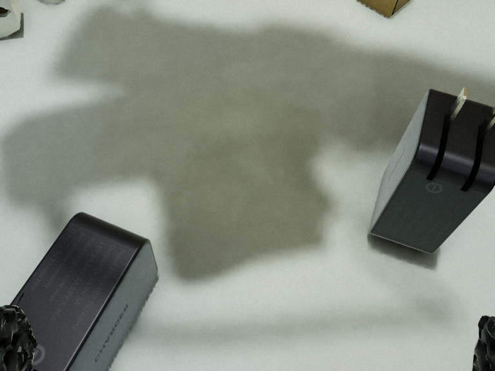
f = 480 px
I need to line up with the black charger at (414, 187). How far sideways? I need it in cm. Just the number. Count right as positive. -> +6.1
Lateral offset direction of pixel (329, 300) relative to the TCP: left or right? -> right
Please tell me the depth of the black charger at (414, 187) as seen from the camera. I need it in cm. Just the number. -> 18.1
Quick check: fingertips to pixel (329, 300), along the approach axis, how far? I need it in cm. Just the number. -> 8.7
